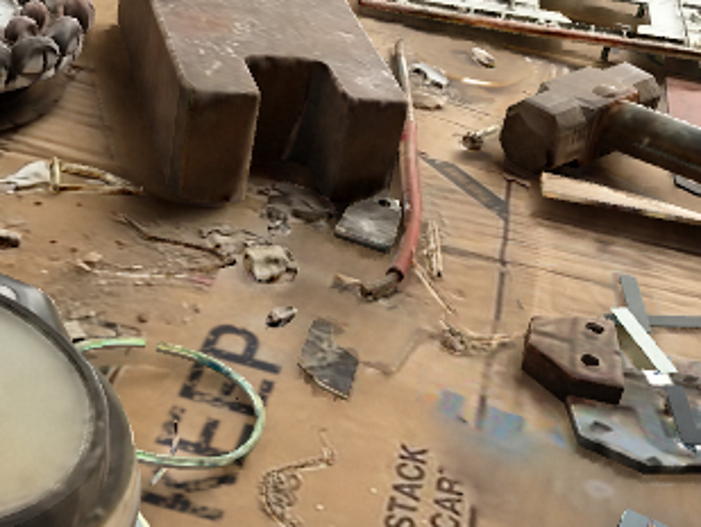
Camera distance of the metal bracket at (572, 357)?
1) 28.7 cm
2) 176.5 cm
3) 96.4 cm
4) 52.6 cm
4)
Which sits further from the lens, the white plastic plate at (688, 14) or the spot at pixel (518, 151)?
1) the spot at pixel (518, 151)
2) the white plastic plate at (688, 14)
2)
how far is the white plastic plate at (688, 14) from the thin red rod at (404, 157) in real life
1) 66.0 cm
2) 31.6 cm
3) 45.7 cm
2)
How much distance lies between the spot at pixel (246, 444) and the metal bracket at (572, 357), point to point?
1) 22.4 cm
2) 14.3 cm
2)
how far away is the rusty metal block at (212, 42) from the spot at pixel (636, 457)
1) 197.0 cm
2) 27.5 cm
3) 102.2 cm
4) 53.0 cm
2)
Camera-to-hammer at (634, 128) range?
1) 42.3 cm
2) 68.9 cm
2)
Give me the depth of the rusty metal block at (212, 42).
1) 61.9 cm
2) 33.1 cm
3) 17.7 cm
1)
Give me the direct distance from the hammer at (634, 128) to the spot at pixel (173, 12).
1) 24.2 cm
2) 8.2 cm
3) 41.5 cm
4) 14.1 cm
1)
